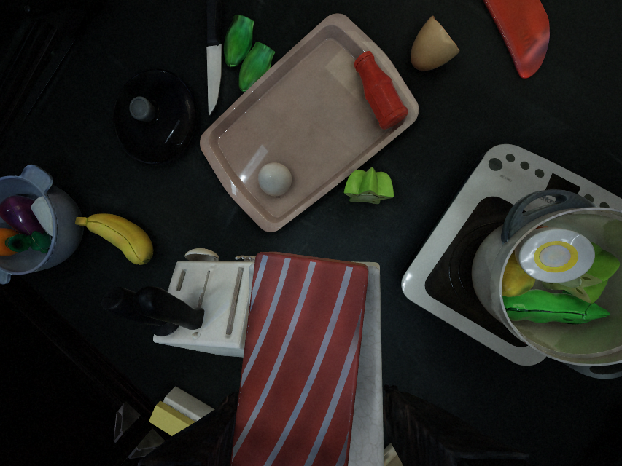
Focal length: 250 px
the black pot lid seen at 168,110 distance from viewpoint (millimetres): 284
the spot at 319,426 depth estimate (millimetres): 52
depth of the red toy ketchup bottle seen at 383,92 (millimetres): 251
